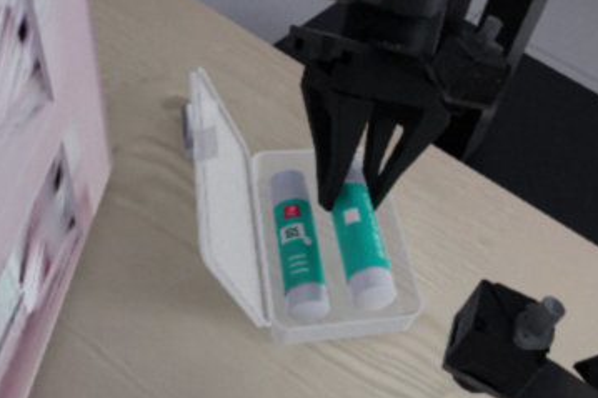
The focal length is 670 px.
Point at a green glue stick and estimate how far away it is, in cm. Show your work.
Position in the image: (353, 207)
Edges: (330, 211), (371, 199)
Size in pixels = sqrt((371 - 330)**2 + (211 - 199)**2) = 43 px
Actual size ~ 2.5 cm
Distance from the camera = focal length * actual size / size in pixels = 670 * 2.5 / 43 = 39.0 cm
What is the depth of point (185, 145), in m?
0.46
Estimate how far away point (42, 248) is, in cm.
36.7
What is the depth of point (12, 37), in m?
0.29
